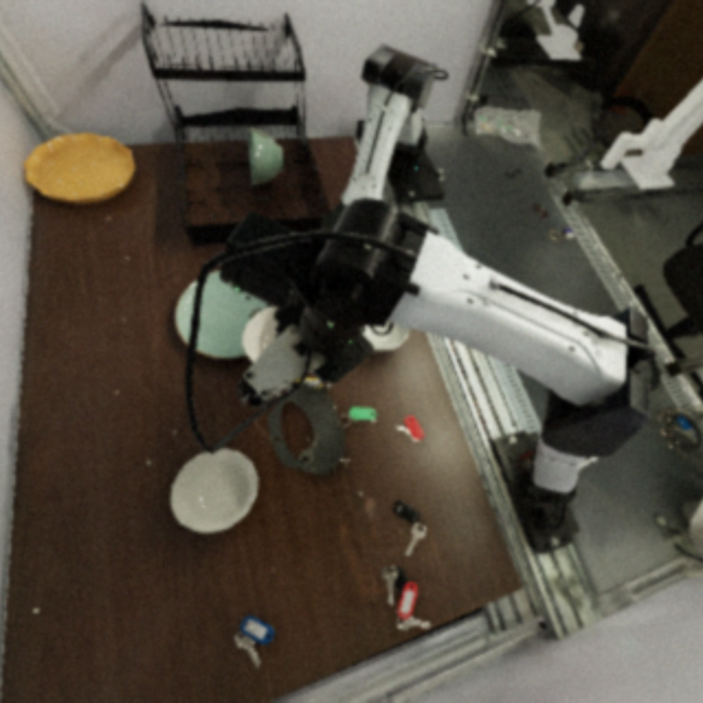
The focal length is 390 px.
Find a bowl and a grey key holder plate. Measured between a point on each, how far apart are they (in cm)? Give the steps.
Bowl: at (209, 495), depth ~ 60.4 cm
Grey key holder plate: at (328, 433), depth ~ 68.3 cm
Difference in the image plane ~ 18.6 cm
Depth difference = 68.3 - 60.4 = 7.9 cm
Total distance = sqrt(difference in the image plane**2 + depth difference**2) = sqrt(18.6**2 + 7.9**2) = 20.2 cm
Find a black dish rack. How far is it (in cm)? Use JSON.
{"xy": [238, 115], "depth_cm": 97.1}
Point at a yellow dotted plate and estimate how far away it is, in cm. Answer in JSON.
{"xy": [91, 181], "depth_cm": 81.7}
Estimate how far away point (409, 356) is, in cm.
78.9
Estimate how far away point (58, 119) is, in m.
0.864
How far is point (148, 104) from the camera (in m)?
0.891
